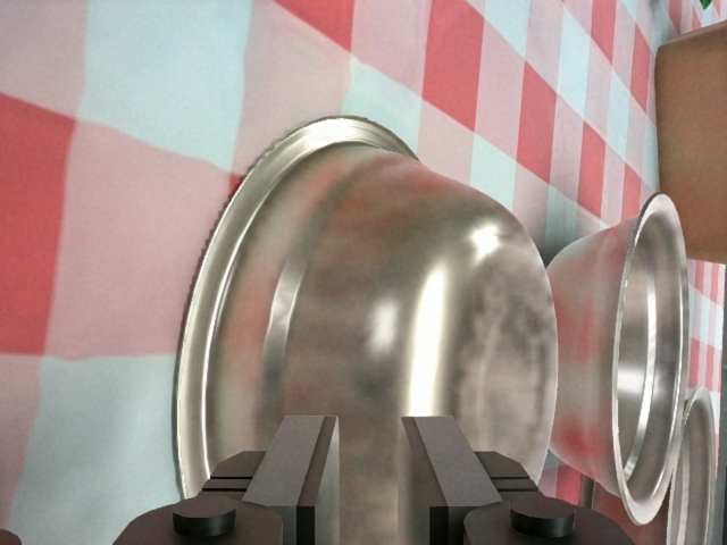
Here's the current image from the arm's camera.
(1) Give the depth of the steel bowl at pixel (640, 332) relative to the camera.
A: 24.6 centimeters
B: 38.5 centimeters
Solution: B: 38.5 centimeters
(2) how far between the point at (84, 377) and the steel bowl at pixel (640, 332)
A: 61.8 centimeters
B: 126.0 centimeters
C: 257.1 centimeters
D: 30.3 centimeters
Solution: D: 30.3 centimeters
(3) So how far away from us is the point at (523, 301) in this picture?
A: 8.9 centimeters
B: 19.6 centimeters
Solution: B: 19.6 centimeters
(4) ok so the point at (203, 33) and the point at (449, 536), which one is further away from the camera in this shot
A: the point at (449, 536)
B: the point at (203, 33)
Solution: B: the point at (203, 33)
